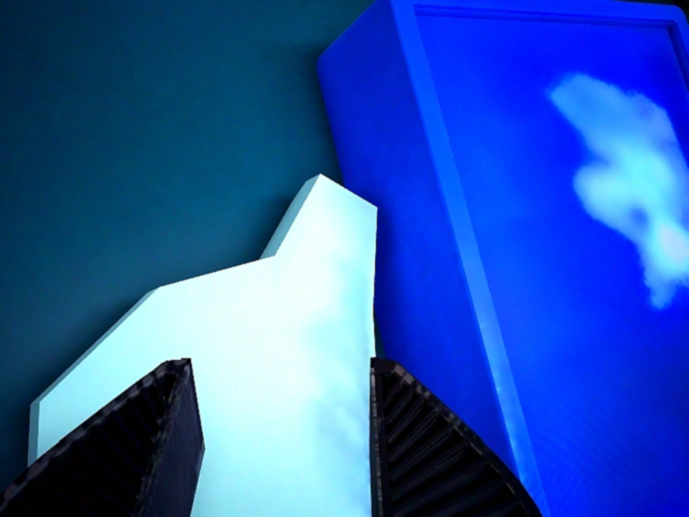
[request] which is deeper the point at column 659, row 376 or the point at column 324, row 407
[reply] The point at column 659, row 376
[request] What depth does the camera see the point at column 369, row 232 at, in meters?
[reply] 0.262 m
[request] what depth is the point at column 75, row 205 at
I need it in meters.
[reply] 0.247 m
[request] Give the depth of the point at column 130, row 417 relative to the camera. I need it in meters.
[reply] 0.114 m
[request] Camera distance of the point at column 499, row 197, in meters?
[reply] 0.265 m
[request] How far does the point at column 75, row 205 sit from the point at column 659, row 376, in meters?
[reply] 0.254 m
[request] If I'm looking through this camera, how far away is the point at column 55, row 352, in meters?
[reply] 0.231 m
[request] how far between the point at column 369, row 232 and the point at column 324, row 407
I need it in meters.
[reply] 0.073 m
